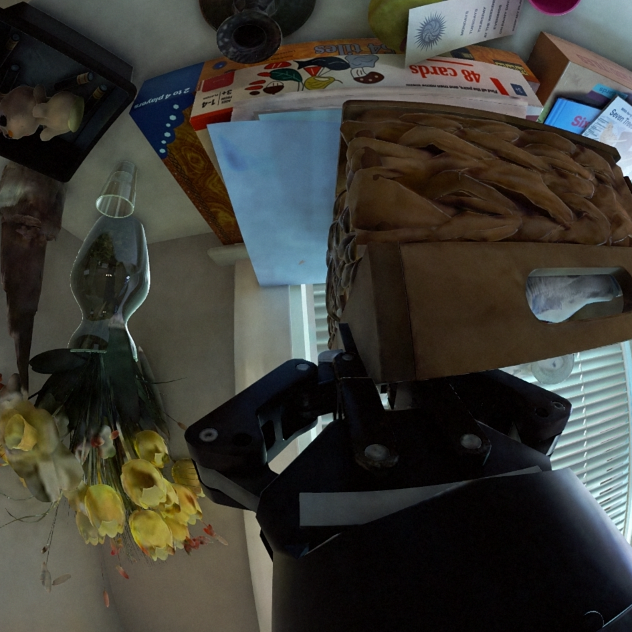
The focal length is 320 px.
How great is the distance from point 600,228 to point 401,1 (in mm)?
193

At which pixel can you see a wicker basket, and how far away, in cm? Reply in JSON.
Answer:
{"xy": [454, 248], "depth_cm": 10.3}

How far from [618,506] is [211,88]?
831mm

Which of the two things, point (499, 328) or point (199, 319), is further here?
point (199, 319)

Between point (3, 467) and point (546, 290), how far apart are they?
1.957 ft

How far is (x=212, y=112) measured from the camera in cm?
18.8

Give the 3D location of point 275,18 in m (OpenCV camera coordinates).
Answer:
(-0.032, -0.236, 0.179)

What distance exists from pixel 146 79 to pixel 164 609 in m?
0.779

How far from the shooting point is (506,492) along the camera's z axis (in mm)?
36

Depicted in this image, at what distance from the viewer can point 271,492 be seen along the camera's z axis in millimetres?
68

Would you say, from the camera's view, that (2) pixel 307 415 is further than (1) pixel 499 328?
Yes

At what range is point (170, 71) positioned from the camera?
0.226 m

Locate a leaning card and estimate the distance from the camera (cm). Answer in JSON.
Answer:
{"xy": [455, 15], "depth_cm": 14.6}

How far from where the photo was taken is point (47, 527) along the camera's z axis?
30.3 cm

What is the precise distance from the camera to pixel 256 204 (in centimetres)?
28.4

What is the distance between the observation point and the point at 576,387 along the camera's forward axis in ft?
1.328

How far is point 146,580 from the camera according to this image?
0.384 meters

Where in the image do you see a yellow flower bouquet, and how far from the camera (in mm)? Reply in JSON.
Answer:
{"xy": [106, 405], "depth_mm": 368}

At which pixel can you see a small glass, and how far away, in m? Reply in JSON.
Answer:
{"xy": [124, 174], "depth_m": 0.323}

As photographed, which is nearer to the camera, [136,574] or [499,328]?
[499,328]

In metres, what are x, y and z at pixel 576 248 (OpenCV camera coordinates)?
(0.111, -0.028, 0.104)
